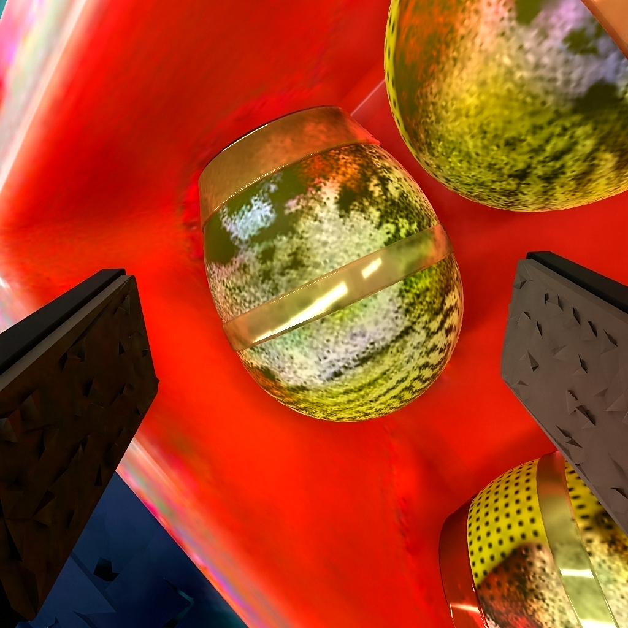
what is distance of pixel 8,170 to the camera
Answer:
0.072 m
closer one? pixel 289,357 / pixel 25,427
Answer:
Pixel 25,427
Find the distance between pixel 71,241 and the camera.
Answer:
0.093 m
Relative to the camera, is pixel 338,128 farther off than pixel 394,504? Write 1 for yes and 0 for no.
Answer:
0
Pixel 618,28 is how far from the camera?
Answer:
0.047 m
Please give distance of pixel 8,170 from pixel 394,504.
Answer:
0.117 m
